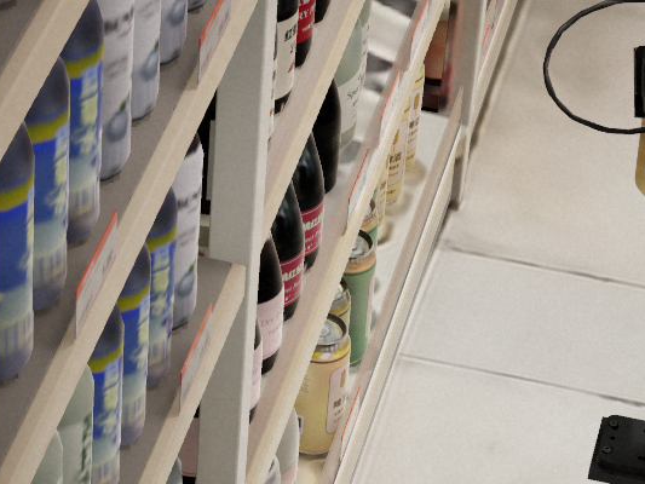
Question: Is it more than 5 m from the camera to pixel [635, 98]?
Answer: Nope.

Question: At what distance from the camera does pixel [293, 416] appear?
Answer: About 3.00 m.

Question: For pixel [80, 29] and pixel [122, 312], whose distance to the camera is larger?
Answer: Pixel [122, 312].

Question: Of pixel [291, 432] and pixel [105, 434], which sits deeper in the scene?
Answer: Pixel [291, 432].

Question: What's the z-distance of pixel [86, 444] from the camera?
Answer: About 2.04 m.

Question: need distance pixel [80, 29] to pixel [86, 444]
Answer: About 0.34 m.

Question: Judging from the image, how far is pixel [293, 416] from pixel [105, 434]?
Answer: About 0.89 m.

